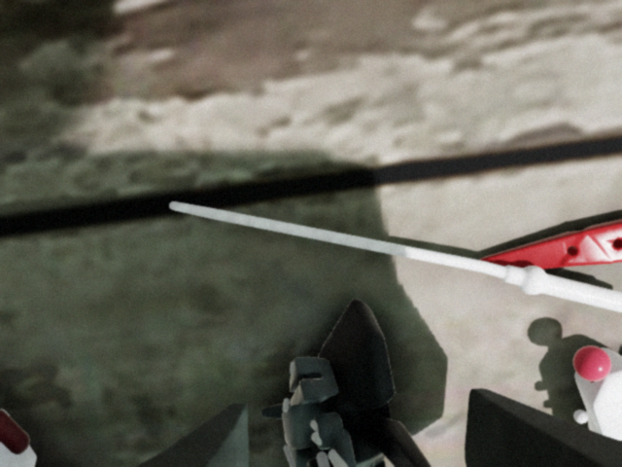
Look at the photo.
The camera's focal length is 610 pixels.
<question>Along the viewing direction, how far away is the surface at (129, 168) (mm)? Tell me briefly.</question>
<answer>Somewhere near 104 mm.</answer>
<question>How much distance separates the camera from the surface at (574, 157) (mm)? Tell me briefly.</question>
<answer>104 mm, roughly.</answer>
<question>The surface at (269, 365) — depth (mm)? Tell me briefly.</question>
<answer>116 mm from the camera.</answer>
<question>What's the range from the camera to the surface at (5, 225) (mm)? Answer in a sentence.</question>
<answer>It's roughly 107 mm from the lens.</answer>
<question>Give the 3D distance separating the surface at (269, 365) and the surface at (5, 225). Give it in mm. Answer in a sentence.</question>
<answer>That's roughly 53 mm.</answer>
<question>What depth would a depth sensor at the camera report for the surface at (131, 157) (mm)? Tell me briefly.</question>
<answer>Roughly 104 mm from the viewpoint.</answer>
